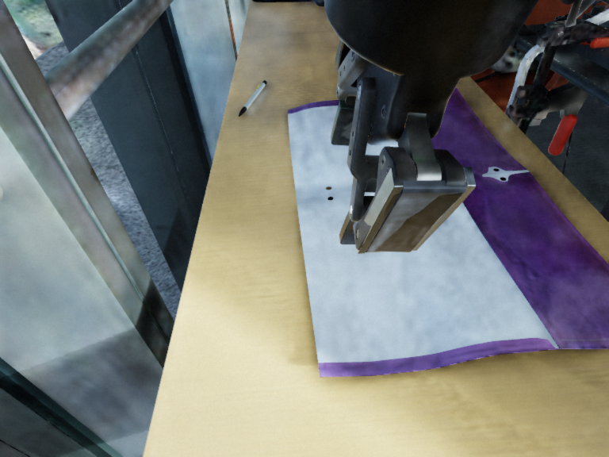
1. Answer this for the image: the surface at (40, 101) closer to the camera than the surface at (474, 185)? Answer yes or no.
No.
2. How far off is the surface at (508, 236) from whoever took this picture?
396 mm.
3. What distance is the surface at (293, 327) from the camera at?
338 mm.
4. The surface at (564, 244) further away than the surface at (223, 443)? Answer yes or no.
Yes.
5. Taking 300 mm as the threshold, is the surface at (255, 286) beyond it from the camera? Answer yes or no.
Yes.
